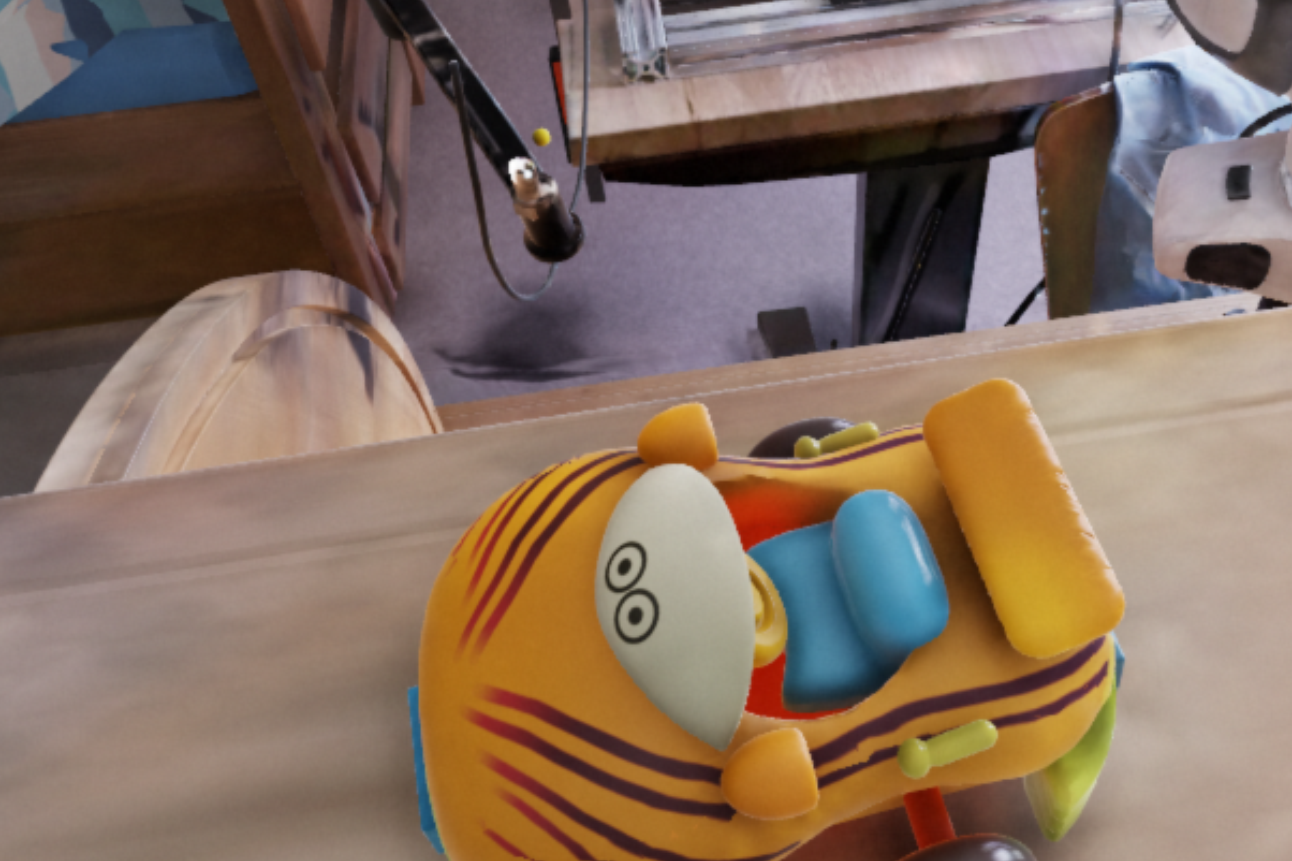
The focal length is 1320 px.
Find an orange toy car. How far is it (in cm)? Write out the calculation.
Pixel: (859, 668)
Opposite edges: (412, 732), (1122, 672)
Size in the image = √((1122 - 412)² + (732 - 672)²) = 713 px
Actual size ≈ 11.4 cm
Distance = focal length × actual size / size in the image = 1320 × 11.4 / 713 = 21.1 cm
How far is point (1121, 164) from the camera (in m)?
0.908
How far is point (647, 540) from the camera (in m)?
0.205
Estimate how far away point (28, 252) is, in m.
1.728
